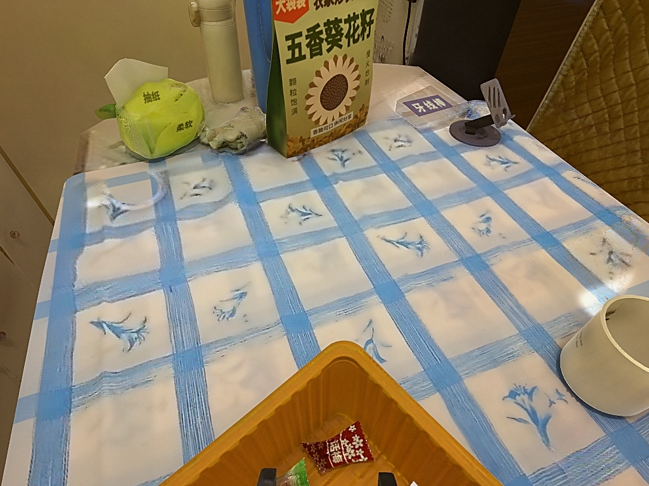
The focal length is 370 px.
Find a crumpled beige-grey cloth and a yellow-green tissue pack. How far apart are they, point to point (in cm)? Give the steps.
Crumpled beige-grey cloth: at (238, 134), depth ~ 60.6 cm
Yellow-green tissue pack: at (143, 119), depth ~ 56.5 cm
Difference across the image ~ 13.5 cm
Depth difference = 60.6 - 56.5 = 4.1 cm
Total distance = sqrt(difference across the image**2 + depth difference**2) = sqrt(13.5**2 + 4.1**2) = 14.1 cm
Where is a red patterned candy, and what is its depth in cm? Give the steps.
Location: (350, 442)
Edges: (314, 460), (366, 440)
Apparent span = sqrt((366 - 314)**2 + (460 - 440)**2) = 56 px
Actual span ~ 4.8 cm
Depth = focal length * actual span / apparent span = 370 * 4.8 / 56 = 31.7 cm
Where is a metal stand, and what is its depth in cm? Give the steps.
Location: (469, 135)
Edges: (467, 144), (503, 95)
Apparent span = sqrt((503 - 467)**2 + (144 - 95)**2) = 61 px
Actual span ~ 10.0 cm
Depth = focal length * actual span / apparent span = 370 * 10.0 / 61 = 60.7 cm
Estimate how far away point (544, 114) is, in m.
1.01
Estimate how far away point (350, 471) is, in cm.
31.2
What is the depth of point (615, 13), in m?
0.82
